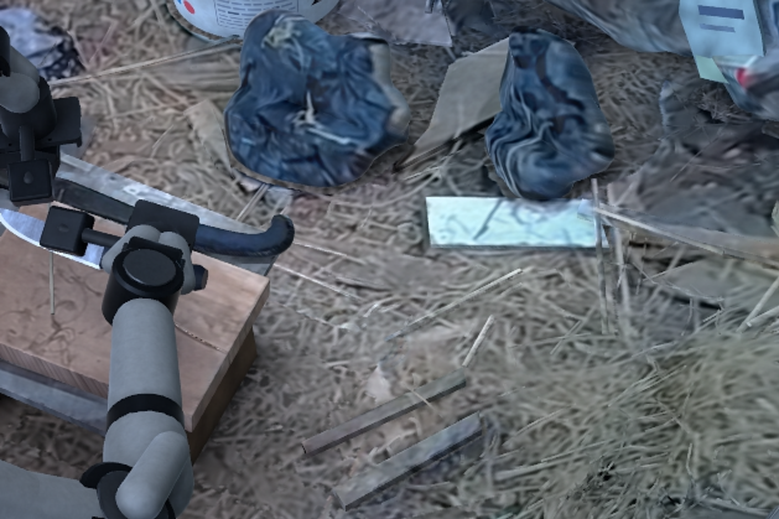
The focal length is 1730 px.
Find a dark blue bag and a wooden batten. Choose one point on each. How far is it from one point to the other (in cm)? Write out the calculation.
Dark blue bag: pixel (544, 74), depth ≈ 218.3 cm
Wooden batten: pixel (398, 466), depth ≈ 196.1 cm
Difference in the image plane ≈ 50.5 cm
Depth difference = 218.3 - 196.1 = 22.2 cm
Distance = √(difference in the image plane² + depth difference²) = √(50.5² + 22.2²) = 55.2 cm
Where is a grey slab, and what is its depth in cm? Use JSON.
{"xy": [37, 385], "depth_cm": 182.8}
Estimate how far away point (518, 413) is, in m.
2.023
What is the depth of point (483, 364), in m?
2.070
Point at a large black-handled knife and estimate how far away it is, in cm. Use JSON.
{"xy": [248, 248], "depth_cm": 193.6}
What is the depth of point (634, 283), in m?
2.152
